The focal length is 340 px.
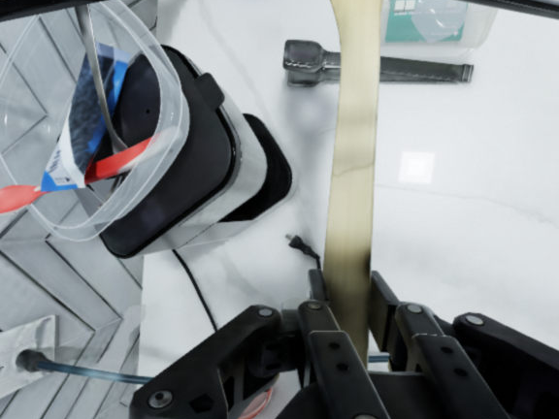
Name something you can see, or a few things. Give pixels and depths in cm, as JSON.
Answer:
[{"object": "red spoon", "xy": [24, 195], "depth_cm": 26.2}, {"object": "silver utensil", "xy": [307, 75], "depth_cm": 51.2}, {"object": "wooden spatula", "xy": [361, 73], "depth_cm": 15.5}, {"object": "steel fork", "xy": [82, 14], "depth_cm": 24.9}]

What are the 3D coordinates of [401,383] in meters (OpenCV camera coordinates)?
(0.032, 0.046, 0.088)

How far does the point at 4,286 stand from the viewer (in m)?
0.351

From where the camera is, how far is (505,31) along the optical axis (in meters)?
0.452

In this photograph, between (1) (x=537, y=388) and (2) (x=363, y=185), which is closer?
(1) (x=537, y=388)

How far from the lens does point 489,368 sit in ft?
0.386

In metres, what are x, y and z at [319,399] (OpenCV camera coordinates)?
(0.010, 0.047, 0.081)

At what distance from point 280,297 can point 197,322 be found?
15.9 cm

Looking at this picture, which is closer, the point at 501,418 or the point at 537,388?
the point at 501,418

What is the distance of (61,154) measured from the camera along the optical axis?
258mm

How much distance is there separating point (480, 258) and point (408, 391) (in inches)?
17.23

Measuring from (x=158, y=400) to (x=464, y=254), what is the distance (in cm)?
47.6

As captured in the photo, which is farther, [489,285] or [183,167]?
[489,285]

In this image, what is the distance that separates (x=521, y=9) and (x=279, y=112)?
47.1 centimetres

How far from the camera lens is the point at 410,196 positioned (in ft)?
1.566

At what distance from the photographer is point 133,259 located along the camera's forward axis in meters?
0.559

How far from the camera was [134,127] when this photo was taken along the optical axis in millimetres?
288

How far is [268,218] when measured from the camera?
1.733ft
